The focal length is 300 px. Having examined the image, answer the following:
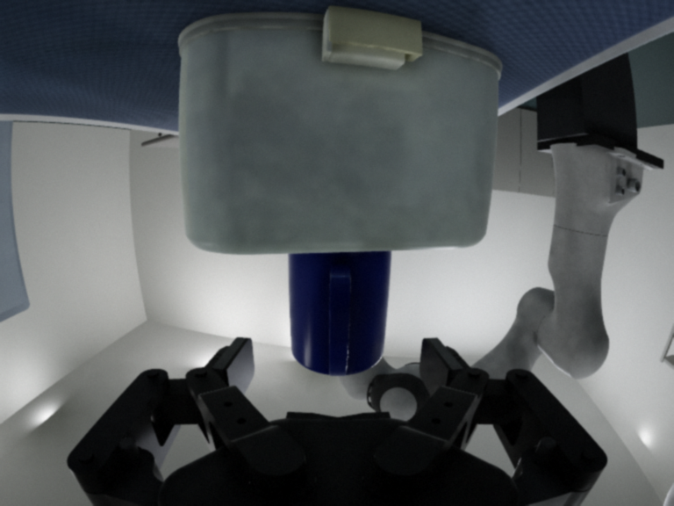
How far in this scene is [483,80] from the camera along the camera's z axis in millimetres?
129

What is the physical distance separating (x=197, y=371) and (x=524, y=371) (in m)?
0.121

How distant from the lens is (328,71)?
4.56 inches

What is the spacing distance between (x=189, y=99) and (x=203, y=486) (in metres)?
0.145

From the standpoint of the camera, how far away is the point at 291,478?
0.046m

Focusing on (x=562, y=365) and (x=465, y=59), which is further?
(x=562, y=365)

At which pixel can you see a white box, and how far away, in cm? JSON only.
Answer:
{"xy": [338, 119], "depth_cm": 12.3}

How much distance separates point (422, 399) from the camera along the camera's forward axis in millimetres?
453

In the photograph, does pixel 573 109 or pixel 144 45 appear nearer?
pixel 144 45

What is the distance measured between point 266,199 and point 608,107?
1.703 feet

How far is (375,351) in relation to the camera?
196 mm

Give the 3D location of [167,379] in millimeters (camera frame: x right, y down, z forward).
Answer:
(-62, 46, 89)

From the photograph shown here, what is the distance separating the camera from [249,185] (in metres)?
0.123

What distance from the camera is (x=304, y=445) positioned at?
0.064m

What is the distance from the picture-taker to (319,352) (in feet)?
0.611

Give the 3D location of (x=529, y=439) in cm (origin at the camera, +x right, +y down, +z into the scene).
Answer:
(5.9, 5.7, 6.5)

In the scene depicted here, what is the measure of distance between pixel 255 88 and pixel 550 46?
0.148 m
